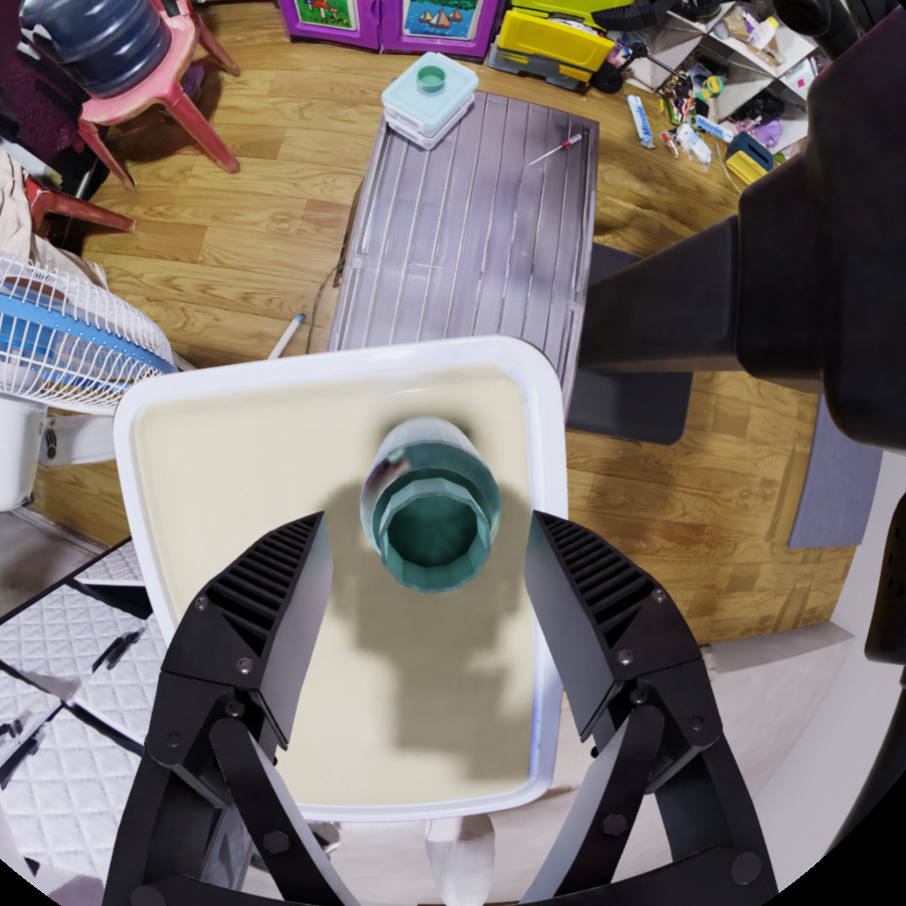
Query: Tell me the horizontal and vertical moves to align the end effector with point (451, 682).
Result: Right: 2.1cm / down: 17.4cm
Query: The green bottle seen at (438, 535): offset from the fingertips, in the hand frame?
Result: Right: 0.4cm / down: 0.7cm / forward: 0.7cm
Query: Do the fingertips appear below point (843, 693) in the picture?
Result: No
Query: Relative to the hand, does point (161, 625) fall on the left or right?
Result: Left
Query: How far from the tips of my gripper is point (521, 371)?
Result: About 12.2cm
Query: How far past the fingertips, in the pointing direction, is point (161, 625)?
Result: About 5.1cm
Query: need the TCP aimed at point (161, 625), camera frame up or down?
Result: Down
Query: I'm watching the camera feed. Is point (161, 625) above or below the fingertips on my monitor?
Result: Below
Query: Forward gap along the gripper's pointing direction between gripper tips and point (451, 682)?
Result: About 5.0cm
